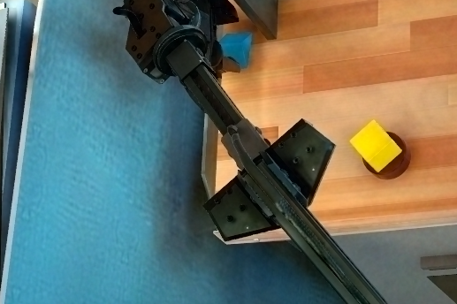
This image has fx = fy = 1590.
Check whether the width of the yellow cube is under 0.07m. Return a boolean. True
What's the z-distance of the yellow cube from the camera? Its depth is about 1.42m.
